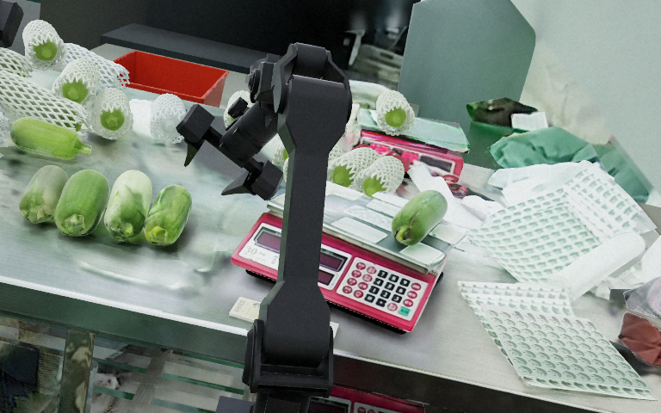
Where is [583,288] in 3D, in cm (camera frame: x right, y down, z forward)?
(46.5, 15.1, 139.0)

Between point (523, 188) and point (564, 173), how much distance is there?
4.02 inches

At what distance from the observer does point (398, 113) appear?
1.856 m

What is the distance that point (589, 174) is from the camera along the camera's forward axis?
1678mm

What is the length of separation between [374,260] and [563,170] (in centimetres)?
85.4

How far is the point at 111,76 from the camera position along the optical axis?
78.84 inches

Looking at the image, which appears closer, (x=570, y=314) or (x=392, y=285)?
(x=392, y=285)

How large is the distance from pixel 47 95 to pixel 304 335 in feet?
3.514

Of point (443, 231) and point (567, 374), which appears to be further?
point (443, 231)

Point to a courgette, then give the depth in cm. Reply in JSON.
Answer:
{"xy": [167, 212], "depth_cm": 123.6}

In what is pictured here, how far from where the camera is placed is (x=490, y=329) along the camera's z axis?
1209 mm

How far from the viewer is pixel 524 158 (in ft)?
6.923

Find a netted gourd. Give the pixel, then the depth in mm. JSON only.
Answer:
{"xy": [40, 40], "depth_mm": 1736}

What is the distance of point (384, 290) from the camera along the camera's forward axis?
1.125m

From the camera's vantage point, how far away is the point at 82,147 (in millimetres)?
1511

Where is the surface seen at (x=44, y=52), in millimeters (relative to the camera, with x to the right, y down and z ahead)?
(-663, -356, 1754)

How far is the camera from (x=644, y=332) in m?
1.274

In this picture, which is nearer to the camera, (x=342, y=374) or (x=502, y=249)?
(x=342, y=374)

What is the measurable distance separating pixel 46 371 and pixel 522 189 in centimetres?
117.2
